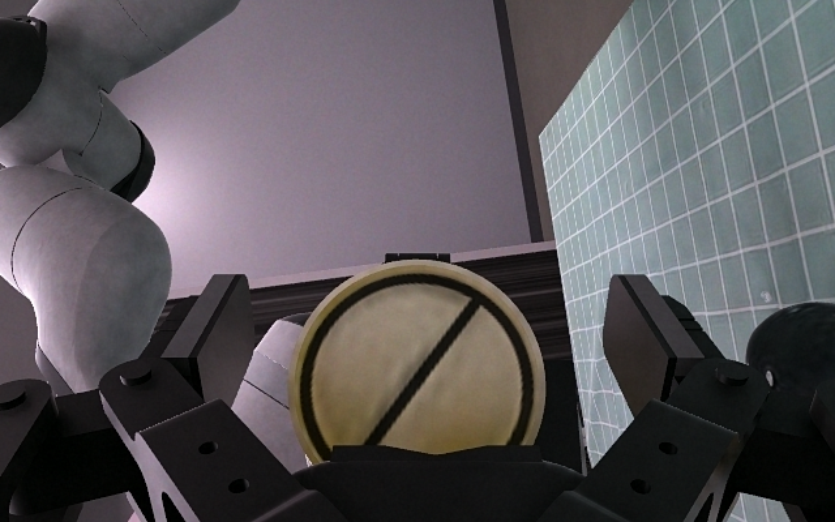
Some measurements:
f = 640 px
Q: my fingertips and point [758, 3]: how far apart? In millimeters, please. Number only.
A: 441
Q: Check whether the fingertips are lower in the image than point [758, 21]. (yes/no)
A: yes
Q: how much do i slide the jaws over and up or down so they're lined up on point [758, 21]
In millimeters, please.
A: right 247 / up 33
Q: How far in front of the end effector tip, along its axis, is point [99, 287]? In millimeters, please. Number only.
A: 279
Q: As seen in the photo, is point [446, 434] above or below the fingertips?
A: below
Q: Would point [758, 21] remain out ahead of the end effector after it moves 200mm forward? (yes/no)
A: yes
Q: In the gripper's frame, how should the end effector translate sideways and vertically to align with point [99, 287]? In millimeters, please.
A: left 237 / down 144
